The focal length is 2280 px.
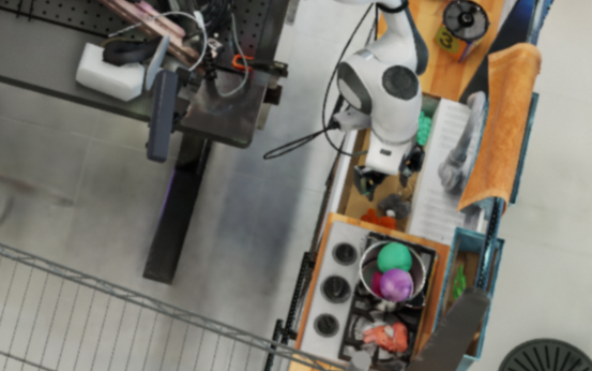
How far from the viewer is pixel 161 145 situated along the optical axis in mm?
4044

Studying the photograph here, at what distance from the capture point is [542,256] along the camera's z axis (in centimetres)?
521.9

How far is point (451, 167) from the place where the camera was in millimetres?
4552

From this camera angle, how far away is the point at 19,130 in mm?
5145

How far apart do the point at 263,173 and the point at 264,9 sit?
0.731 meters

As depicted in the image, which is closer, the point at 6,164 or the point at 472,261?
the point at 472,261

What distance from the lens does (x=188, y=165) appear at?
16.692ft

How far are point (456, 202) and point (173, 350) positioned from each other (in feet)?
2.533

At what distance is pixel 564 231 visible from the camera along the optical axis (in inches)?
207.04

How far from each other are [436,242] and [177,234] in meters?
0.745

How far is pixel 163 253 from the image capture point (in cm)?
502.4

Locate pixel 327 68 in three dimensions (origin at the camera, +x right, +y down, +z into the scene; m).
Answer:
(0.073, -0.275, 5.349)

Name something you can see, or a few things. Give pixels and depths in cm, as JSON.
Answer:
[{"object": "green ball", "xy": [398, 261], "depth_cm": 437.1}, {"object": "orange towel", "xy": [507, 100], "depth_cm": 412.6}, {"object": "gray toy", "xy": [391, 209], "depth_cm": 464.5}]

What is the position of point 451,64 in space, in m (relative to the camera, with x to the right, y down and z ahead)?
(0.322, -0.250, 4.730)

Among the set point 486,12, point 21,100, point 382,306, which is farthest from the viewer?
point 21,100

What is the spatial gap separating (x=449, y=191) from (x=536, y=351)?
26.28 inches

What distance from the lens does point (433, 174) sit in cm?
460.6

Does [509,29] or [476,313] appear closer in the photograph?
[476,313]
